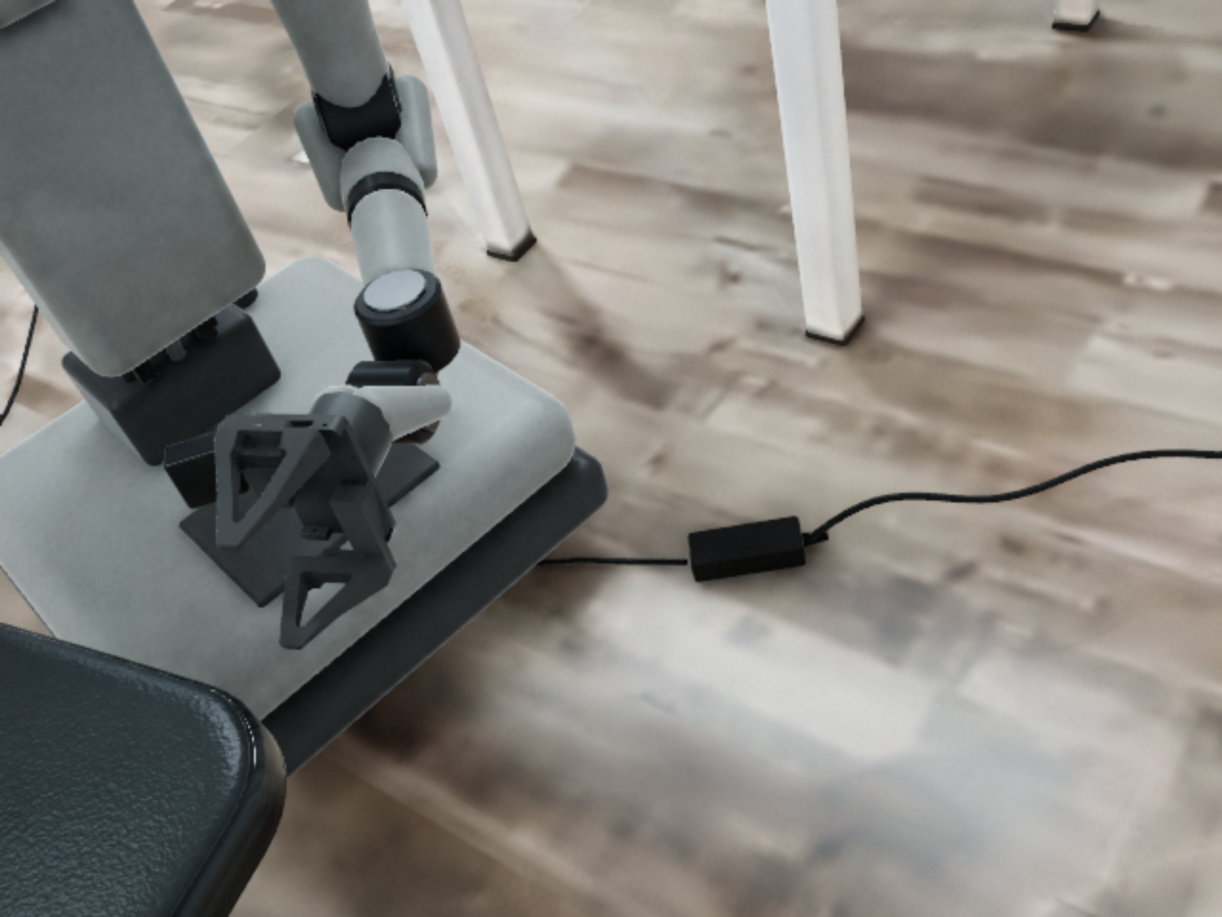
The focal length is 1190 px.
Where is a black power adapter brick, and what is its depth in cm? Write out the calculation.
Location: (707, 553)
Edges: (689, 558), (828, 536)
Size in the image = sqrt((828 - 689)^2 + (558 - 536)^2) = 141 px
Real size: about 13.8 cm
Depth = focal length * real size / size in the image = 1190 * 13.8 / 141 = 116.5 cm
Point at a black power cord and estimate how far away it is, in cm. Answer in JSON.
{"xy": [1207, 453], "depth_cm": 111.9}
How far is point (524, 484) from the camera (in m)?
1.101
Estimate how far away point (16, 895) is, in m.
0.613
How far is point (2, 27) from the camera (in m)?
0.793
